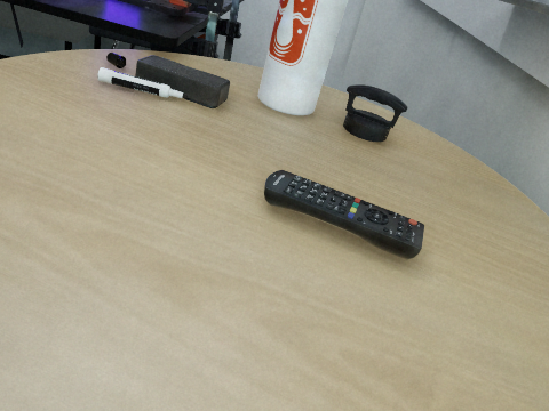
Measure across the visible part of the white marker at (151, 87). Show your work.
True span ~ 11.8 cm
Edges: (98, 73), (187, 97)
Span in the image = sqrt((187 - 98)**2 + (97 - 73)**2) = 92 px
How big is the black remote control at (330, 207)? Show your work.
True span ~ 15.7 cm
Edges: (265, 182), (421, 244)
Span in the image = sqrt((421 - 265)**2 + (244 - 182)**2) = 168 px
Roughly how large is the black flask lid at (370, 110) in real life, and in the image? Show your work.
True span ~ 7.5 cm
Edges: (358, 136), (381, 89)
Span in the image = sqrt((381 - 358)**2 + (136 - 89)**2) = 52 px
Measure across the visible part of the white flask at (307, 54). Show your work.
True span ~ 8.9 cm
Edges: (268, 45), (329, 60)
Span in the image = sqrt((329 - 268)**2 + (60 - 45)**2) = 63 px
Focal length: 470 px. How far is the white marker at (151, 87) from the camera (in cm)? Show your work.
Depth = focal length * true span / span in the image = 470 * 11.8 / 92 = 60.3 cm
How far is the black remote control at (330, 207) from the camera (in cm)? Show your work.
Depth = focal length * true span / span in the image = 470 * 15.7 / 168 = 43.9 cm
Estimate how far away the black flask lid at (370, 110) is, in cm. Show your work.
Depth = focal length * true span / span in the image = 470 * 7.5 / 52 = 67.8 cm
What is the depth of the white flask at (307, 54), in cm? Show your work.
Depth = focal length * true span / span in the image = 470 * 8.9 / 63 = 66.4 cm
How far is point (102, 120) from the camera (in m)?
0.53
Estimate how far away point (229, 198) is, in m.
0.46
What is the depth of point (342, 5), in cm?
61.9
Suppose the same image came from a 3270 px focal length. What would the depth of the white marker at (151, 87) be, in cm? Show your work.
Depth = focal length * true span / span in the image = 3270 * 11.8 / 92 = 419.4 cm
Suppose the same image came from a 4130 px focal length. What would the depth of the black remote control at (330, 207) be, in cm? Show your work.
Depth = focal length * true span / span in the image = 4130 * 15.7 / 168 = 386.0 cm
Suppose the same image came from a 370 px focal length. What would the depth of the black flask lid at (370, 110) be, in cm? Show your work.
Depth = focal length * true span / span in the image = 370 * 7.5 / 52 = 53.4 cm
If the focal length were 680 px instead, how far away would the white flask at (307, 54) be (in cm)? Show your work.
Depth = focal length * true span / span in the image = 680 * 8.9 / 63 = 96.1 cm
